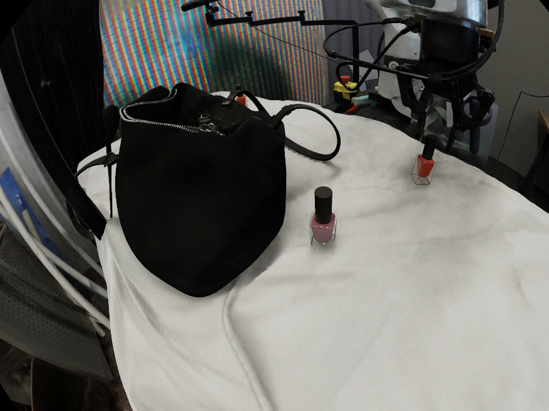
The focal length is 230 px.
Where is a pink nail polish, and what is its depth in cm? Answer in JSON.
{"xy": [319, 236], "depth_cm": 23.5}
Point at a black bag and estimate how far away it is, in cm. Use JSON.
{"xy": [236, 174], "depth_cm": 18.6}
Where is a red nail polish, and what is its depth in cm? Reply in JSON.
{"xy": [422, 169], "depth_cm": 29.5}
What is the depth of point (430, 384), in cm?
13.6
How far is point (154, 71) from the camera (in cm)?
91.0
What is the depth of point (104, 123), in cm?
20.7
